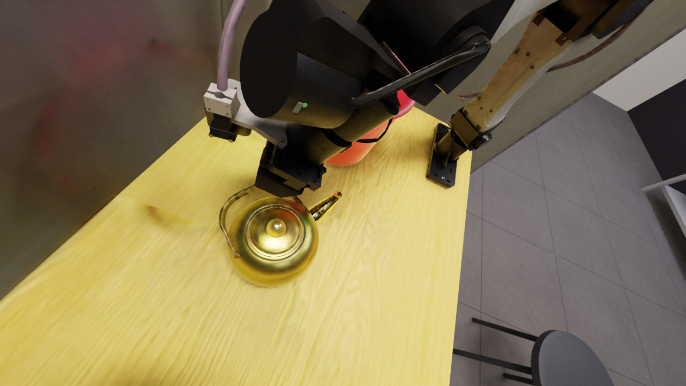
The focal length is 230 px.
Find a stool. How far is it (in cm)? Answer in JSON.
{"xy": [547, 368], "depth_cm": 72.0}
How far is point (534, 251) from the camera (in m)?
1.559
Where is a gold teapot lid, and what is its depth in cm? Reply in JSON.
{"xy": [266, 239], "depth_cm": 29.3}
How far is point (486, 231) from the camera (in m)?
1.518
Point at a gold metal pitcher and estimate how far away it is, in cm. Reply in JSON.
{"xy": [296, 261], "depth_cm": 30.3}
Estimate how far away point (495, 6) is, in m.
0.136
